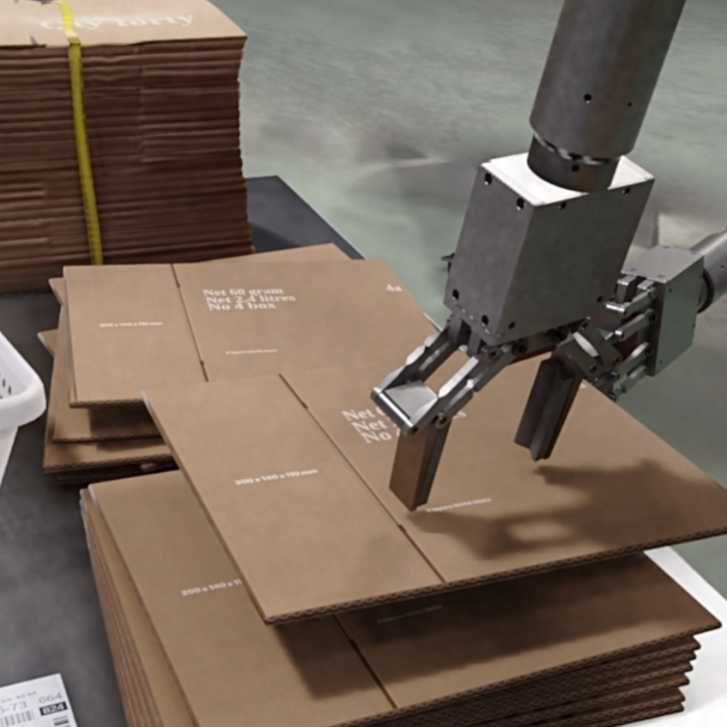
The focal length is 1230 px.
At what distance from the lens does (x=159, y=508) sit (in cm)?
77.1

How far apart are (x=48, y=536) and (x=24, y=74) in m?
0.467

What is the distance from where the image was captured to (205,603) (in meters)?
0.686

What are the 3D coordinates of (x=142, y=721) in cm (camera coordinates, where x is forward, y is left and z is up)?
(64.0, 11.5, -18.5)

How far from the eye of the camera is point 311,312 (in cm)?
103.5

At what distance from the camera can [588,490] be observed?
723 millimetres

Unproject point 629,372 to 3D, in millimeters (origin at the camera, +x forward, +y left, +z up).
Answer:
(968, -208, -7)

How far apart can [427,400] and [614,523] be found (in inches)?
5.73

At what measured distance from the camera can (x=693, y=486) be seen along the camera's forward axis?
734 mm

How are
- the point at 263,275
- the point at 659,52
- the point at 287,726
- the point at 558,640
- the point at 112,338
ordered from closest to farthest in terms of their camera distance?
the point at 659,52
the point at 287,726
the point at 558,640
the point at 112,338
the point at 263,275

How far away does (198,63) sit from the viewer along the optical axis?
114.1 cm

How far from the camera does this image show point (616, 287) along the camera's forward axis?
0.951 metres

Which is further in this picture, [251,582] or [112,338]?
[112,338]

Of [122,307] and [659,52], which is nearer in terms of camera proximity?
[659,52]

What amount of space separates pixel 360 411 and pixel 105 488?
17.2 cm

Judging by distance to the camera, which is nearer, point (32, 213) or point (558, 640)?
point (558, 640)

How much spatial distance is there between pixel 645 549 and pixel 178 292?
0.517 meters

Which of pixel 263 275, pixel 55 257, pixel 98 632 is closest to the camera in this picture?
pixel 98 632

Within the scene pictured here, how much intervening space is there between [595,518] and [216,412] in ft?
0.812

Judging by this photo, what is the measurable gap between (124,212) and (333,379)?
447 mm

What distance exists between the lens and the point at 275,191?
152.4 cm

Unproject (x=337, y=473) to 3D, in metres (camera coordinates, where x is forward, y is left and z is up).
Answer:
(0.725, 0.015, -0.064)

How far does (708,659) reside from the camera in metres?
0.744
